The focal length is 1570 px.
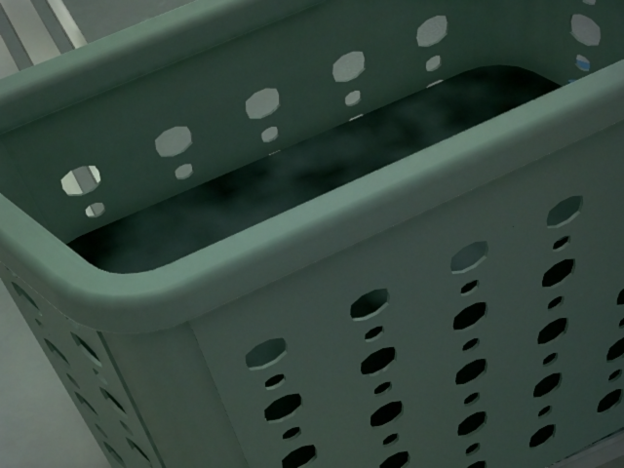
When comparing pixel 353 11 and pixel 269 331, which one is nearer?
pixel 269 331

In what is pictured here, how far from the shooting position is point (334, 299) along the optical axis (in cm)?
57.7

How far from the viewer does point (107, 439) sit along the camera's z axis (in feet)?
2.214

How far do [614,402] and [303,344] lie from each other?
0.210 metres

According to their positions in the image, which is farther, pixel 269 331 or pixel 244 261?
pixel 269 331

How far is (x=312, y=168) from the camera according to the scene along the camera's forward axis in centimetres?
69.5

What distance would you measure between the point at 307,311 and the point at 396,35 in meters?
0.186

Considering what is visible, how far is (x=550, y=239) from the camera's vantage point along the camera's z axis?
618 mm

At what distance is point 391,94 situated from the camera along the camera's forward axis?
0.725m

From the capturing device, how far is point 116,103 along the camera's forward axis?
26.00 inches

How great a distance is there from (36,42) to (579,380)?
0.518 m

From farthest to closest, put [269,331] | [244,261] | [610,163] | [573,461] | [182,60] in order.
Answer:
[573,461] > [182,60] > [610,163] > [269,331] > [244,261]

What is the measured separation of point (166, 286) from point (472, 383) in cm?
17.5

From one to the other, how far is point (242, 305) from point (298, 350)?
4.0 centimetres

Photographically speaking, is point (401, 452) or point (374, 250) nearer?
point (374, 250)

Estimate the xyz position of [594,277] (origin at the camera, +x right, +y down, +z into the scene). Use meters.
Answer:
(0.117, 0.018, 0.648)

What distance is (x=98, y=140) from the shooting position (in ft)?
2.183

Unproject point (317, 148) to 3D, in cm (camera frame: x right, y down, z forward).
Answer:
(0.2, -3.8, 70.6)

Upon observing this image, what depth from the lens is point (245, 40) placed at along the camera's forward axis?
67.5cm

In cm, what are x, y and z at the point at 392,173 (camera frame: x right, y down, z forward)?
(2.8, -2.2, 55.5)

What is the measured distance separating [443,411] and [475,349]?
0.109 ft

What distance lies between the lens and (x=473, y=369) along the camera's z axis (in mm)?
661

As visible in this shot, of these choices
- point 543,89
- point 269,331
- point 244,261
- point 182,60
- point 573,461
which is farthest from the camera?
point 573,461
